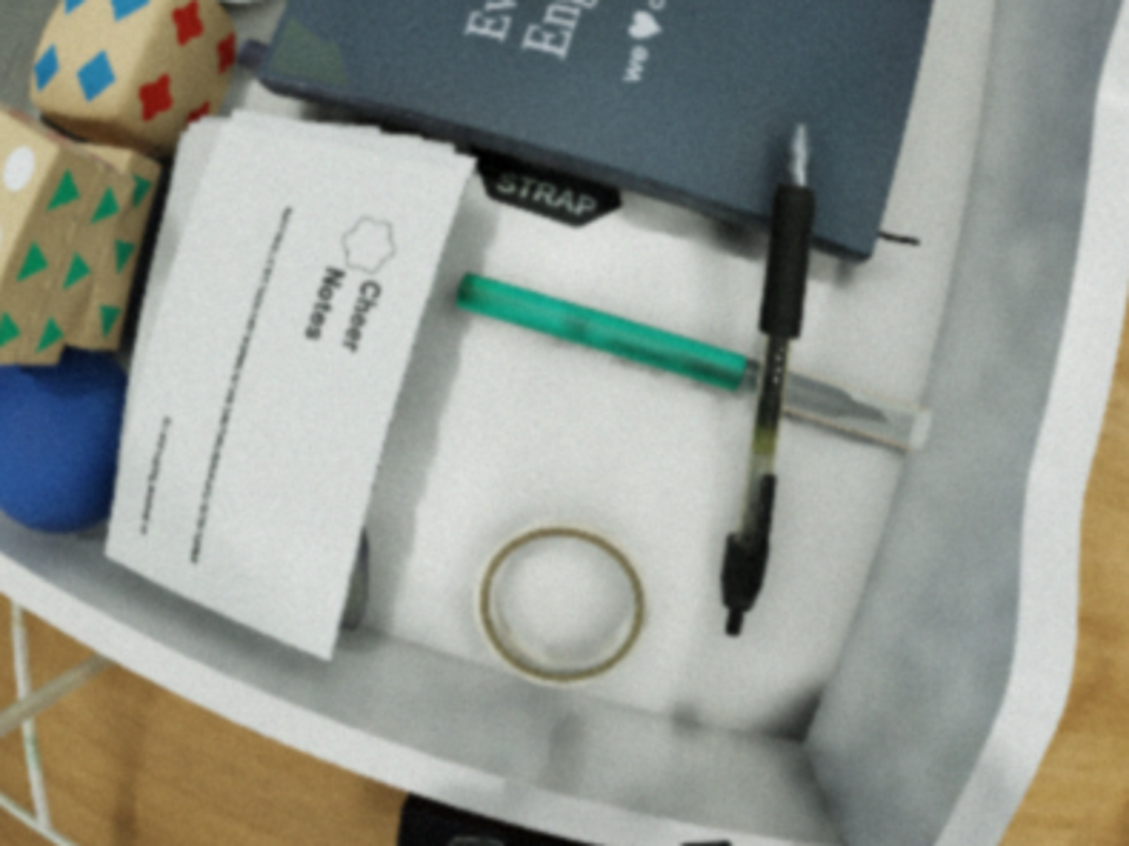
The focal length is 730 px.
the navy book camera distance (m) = 0.177
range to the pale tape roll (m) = 0.186
